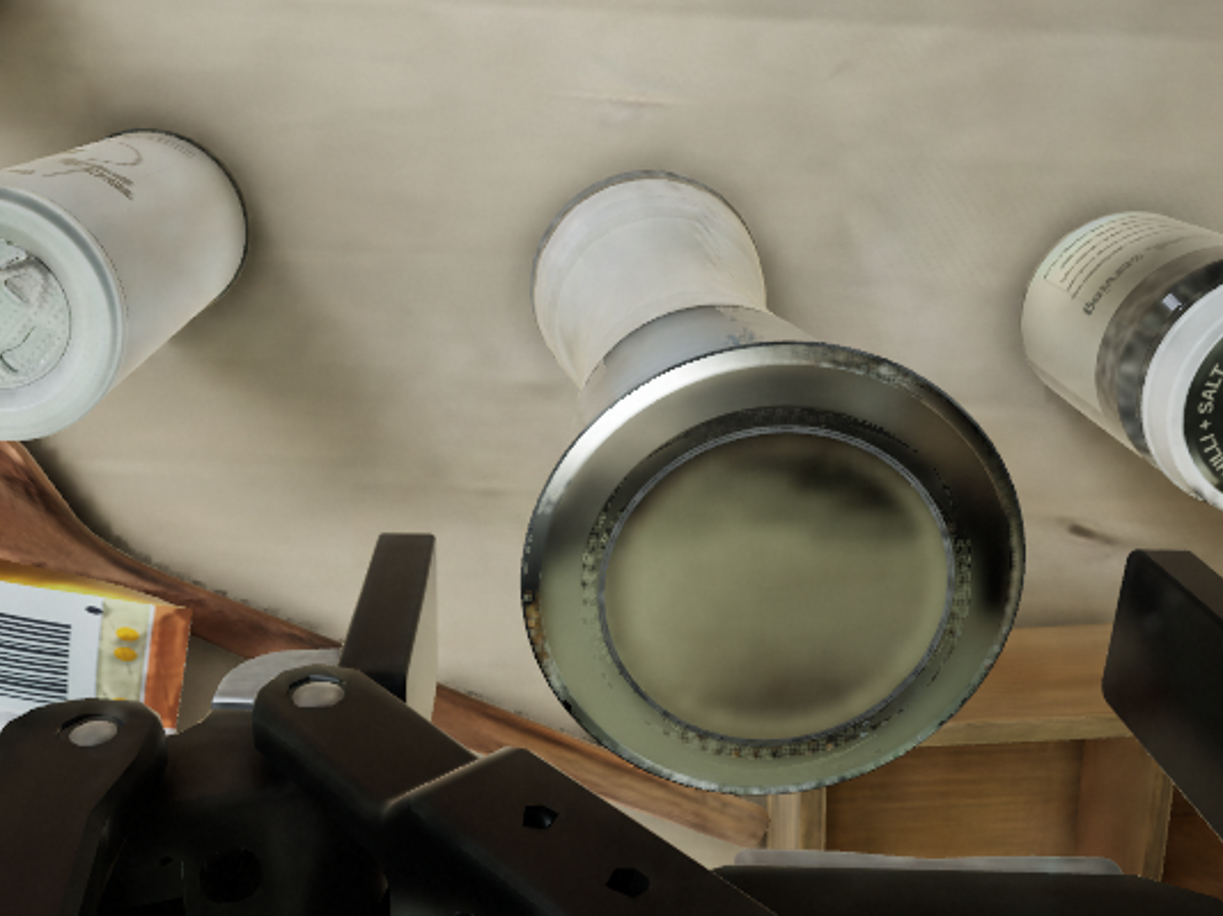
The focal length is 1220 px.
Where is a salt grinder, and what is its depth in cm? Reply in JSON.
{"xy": [847, 506], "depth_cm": 15.4}
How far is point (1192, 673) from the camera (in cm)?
13.7
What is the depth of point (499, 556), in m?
0.366
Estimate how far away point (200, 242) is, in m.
0.287
